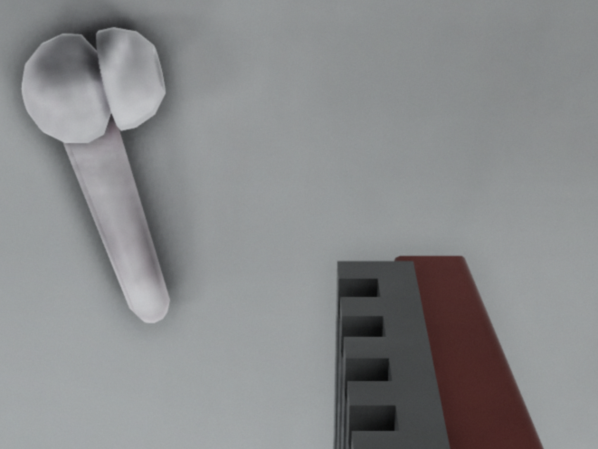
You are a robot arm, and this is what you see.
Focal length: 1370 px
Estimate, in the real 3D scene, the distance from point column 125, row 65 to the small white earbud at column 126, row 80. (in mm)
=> About 1 millimeter, straight-line.
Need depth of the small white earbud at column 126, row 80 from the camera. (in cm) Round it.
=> The small white earbud at column 126, row 80 sits about 10 centimeters away.
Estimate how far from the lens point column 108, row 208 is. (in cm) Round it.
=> The camera is 11 centimeters from point column 108, row 208.
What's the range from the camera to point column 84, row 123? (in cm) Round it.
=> It's 10 centimeters away.
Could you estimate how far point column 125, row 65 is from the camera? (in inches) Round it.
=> Close to 4 inches.
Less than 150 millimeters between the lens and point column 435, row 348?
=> Yes
